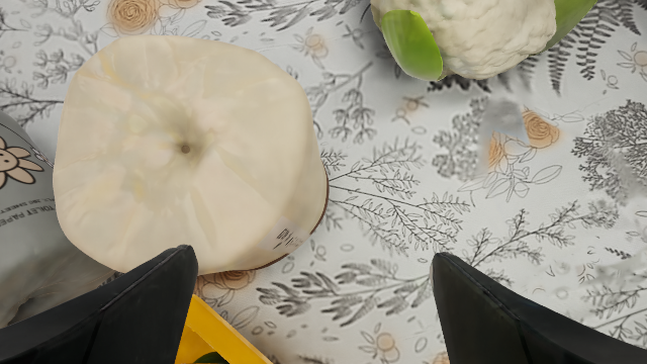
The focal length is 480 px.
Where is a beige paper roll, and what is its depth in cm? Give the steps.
Location: (257, 163)
Opposite edges: (56, 150), (322, 161)
Span in the image = sqrt((322 - 56)^2 + (161 - 150)^2) = 266 px
Actual span ≈ 12.0 cm
Distance from the camera = focal length * actual span / span in the image = 480 * 12.0 / 266 = 21.7 cm
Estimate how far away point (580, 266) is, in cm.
29.4
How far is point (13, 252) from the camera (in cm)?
22.4
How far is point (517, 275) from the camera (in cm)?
29.6
